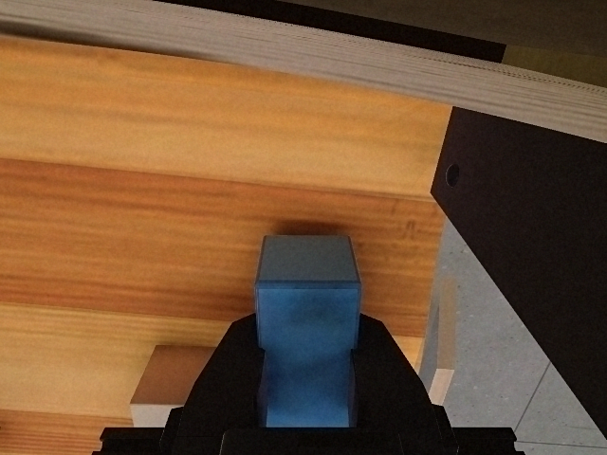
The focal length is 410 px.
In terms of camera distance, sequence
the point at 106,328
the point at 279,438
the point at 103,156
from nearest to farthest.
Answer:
the point at 279,438 → the point at 103,156 → the point at 106,328

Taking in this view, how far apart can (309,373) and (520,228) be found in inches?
2.78

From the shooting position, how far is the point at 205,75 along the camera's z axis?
4.70 inches

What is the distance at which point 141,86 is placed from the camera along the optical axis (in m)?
0.121

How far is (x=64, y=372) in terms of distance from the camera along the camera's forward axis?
173mm

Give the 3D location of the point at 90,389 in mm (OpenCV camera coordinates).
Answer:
(-92, 70, 178)

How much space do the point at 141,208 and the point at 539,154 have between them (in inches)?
4.59

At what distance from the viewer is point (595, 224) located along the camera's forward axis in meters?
0.062

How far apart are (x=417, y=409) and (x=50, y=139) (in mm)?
131

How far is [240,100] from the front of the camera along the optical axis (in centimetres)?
12.3

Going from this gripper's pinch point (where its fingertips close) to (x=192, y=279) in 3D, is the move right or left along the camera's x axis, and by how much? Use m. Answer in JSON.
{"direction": "left", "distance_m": 0.042}

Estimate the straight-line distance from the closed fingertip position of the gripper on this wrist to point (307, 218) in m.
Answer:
0.041

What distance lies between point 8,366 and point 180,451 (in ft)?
0.427

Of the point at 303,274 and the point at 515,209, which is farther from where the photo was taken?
the point at 303,274

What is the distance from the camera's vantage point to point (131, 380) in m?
0.176

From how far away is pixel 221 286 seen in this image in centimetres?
15.3

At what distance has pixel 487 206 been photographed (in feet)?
0.316

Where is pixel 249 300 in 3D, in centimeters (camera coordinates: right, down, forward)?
(-2.0, 2.8, 15.6)

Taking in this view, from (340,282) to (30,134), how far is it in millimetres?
105

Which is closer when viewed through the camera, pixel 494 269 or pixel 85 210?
pixel 494 269

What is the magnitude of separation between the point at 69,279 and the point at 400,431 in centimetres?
12.7

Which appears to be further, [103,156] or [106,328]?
[106,328]

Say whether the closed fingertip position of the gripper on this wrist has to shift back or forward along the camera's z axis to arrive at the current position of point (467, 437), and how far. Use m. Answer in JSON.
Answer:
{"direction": "back", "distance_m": 0.039}

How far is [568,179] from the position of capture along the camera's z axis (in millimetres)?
69

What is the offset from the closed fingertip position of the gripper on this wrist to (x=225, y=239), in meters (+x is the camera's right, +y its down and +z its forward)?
(-0.029, -0.033, 0.007)

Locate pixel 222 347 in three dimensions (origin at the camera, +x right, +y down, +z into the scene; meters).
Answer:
(-0.023, 0.034, 0.116)

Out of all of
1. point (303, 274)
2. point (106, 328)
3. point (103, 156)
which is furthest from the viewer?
point (106, 328)
